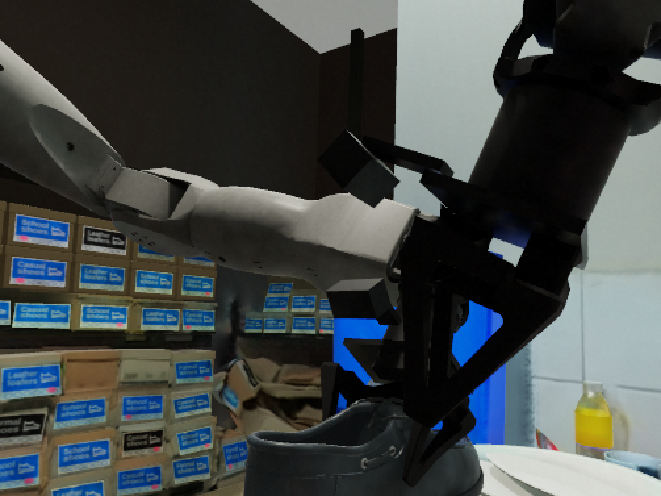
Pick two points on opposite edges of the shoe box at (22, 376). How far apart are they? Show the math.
Real span: about 10.7 cm
Edges: (21, 354), (24, 400)
Span in the image = sqrt((24 - 21)^2 + (400 - 354)^2) = 46 px
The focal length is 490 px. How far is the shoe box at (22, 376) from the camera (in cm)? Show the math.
Depth = focal length * real span / span in the image = 490 * 10.7 / 46 = 114.0 cm
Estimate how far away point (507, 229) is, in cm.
23.2
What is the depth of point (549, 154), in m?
0.204
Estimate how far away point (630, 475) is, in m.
0.665
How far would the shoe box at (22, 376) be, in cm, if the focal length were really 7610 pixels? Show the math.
Depth = focal length * real span / span in the image = 7610 * 10.7 / 46 = 1770.2 cm
